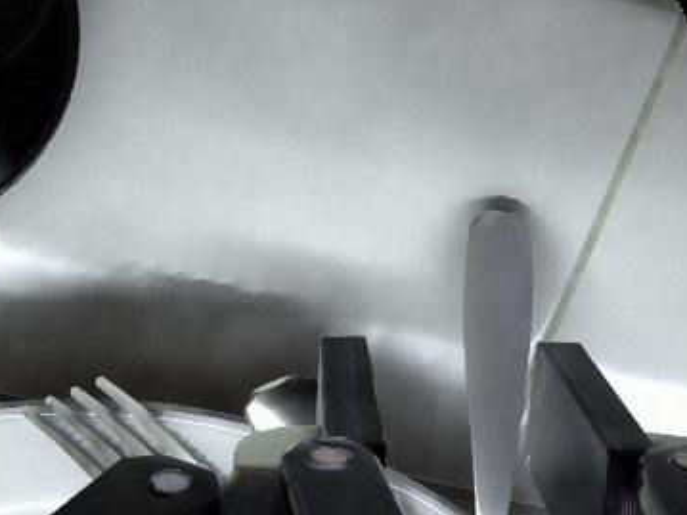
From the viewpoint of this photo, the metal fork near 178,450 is 19.9 cm away.
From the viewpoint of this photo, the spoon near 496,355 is 19.7 cm away.
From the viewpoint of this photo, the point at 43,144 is 15.0 cm away.
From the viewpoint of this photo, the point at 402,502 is 20.7 cm away.
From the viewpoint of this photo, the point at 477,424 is 19.8 cm away.
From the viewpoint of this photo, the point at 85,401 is 18.8 cm away.
